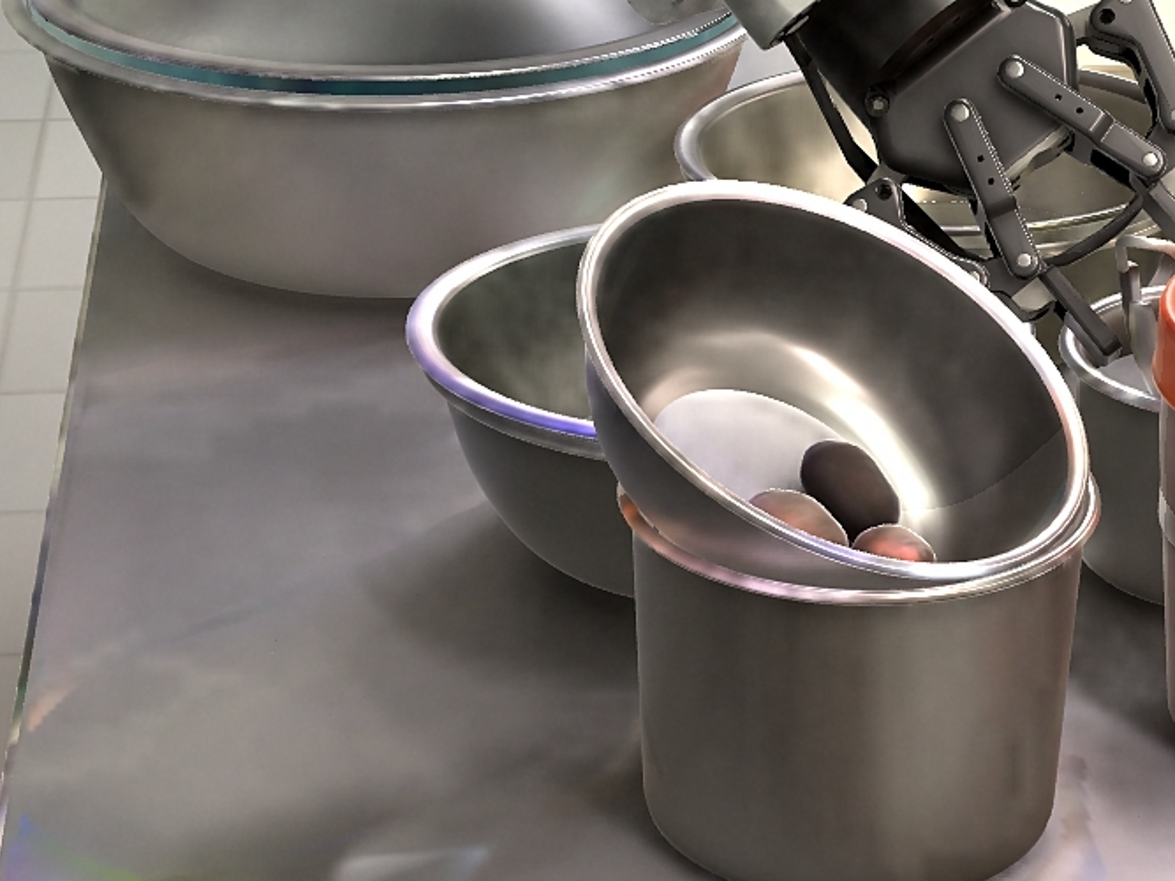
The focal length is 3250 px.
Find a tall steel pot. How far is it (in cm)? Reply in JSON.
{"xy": [805, 681], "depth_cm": 98.5}
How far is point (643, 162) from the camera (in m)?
1.458
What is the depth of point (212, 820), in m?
1.066
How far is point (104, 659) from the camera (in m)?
1.164
